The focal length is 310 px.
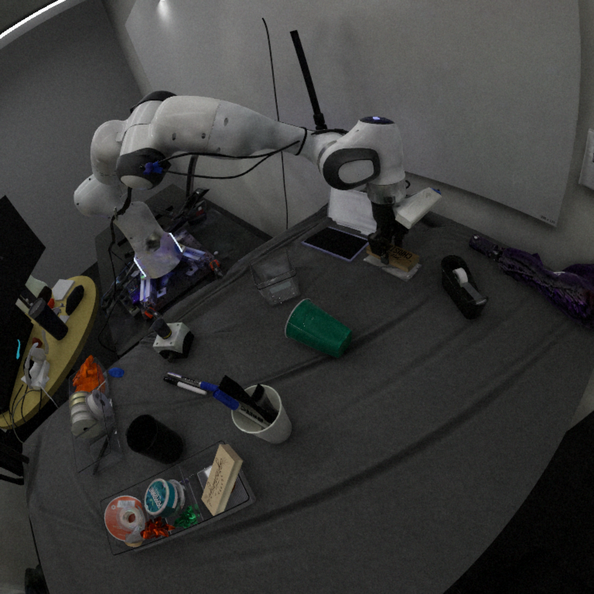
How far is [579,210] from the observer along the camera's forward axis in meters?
0.461

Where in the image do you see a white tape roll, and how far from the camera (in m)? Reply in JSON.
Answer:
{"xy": [94, 406], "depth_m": 0.624}

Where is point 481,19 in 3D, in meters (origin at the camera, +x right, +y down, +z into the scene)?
(0.361, -0.542, 0.351)

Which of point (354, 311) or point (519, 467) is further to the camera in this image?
point (354, 311)

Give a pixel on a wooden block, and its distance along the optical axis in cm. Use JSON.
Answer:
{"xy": [405, 257], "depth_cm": 72.3}

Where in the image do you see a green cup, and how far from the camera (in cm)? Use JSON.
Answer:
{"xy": [313, 319], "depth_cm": 62.4}

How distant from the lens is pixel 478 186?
651mm

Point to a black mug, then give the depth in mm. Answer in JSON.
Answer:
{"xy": [158, 447], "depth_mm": 497}

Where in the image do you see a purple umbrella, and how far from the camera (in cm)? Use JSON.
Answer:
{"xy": [568, 292], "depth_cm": 49.0}

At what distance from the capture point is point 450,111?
1.888ft

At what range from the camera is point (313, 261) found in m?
0.862

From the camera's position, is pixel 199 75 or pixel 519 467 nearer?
pixel 519 467

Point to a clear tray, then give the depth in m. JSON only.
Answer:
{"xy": [86, 462], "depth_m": 0.563}

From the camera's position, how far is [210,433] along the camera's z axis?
58.6 cm

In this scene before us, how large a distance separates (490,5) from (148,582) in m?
1.288

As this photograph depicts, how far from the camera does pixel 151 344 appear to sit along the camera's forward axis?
811 millimetres

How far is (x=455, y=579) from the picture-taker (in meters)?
0.288

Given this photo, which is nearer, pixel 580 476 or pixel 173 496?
pixel 173 496

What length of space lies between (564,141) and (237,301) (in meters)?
0.884

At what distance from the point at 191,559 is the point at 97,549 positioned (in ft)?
0.857

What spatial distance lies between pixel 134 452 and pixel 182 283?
542mm

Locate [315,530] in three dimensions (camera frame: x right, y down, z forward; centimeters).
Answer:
(3.0, 38.8, 41.2)

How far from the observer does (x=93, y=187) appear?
2.199 ft
